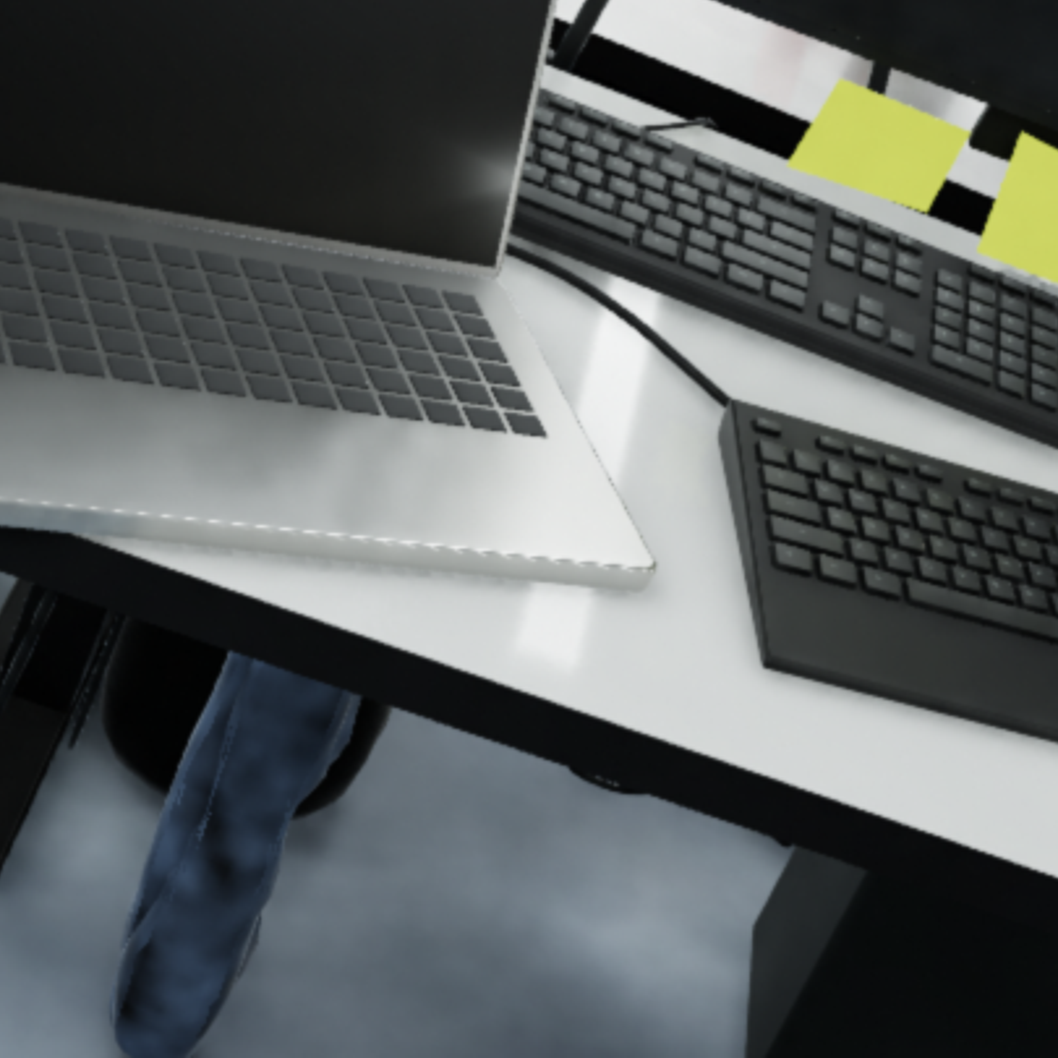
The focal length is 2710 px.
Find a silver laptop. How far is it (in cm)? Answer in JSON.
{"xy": [194, 116], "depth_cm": 119.1}
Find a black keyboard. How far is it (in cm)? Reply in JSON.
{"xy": [1025, 351], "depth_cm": 142.7}
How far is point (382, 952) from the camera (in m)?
2.049
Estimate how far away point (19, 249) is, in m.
1.115
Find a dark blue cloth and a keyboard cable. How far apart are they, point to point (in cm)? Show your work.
Dark blue cloth: pixel (220, 868), depth ≈ 180.3 cm
Keyboard cable: pixel (568, 275), depth ≈ 132.3 cm
Difference across the image ≈ 47.8 cm
Depth difference = 180.3 - 132.3 = 48.0 cm
Total distance = √(difference across the image² + depth difference²) = √(47.8² + 48.0²) = 67.7 cm
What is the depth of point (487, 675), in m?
1.019
